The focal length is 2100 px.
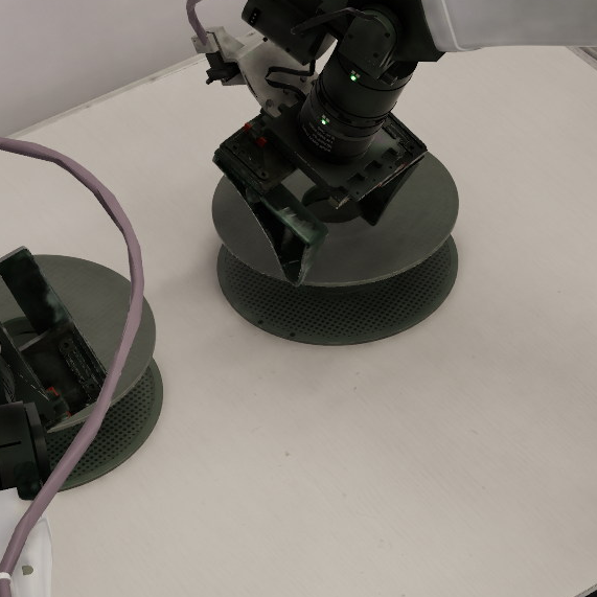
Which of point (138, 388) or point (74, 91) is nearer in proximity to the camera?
point (138, 388)

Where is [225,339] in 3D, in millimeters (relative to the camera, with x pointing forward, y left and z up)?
(1686, 59, -33)

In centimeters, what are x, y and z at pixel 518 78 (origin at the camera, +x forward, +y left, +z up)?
(193.2, -20.2, 20.2)

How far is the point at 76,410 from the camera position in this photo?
1.231 m

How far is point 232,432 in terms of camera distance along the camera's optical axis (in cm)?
160.7

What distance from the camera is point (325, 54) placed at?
197.3 centimetres

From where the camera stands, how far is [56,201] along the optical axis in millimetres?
1827

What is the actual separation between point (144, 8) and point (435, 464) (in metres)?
0.605

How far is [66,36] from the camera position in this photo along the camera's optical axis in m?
1.924

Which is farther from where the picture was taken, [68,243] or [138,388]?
[68,243]

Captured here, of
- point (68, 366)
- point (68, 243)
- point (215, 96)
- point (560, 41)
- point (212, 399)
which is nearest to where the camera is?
point (68, 366)

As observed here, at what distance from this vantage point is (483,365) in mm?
1650

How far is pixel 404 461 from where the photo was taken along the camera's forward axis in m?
1.577

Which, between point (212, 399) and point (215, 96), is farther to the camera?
point (215, 96)

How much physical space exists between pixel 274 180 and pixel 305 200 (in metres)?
0.218

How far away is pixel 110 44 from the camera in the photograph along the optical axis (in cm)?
196.0

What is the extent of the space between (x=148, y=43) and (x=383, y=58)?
0.624m

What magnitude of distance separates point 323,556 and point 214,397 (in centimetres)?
18.6

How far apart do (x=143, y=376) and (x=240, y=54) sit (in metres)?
0.277

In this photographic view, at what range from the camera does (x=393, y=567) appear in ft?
4.920

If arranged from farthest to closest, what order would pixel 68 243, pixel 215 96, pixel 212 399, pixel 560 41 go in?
pixel 215 96 → pixel 68 243 → pixel 212 399 → pixel 560 41

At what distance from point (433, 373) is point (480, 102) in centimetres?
35.7

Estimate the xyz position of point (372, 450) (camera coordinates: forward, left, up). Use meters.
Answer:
(1.587, -0.056, -0.114)
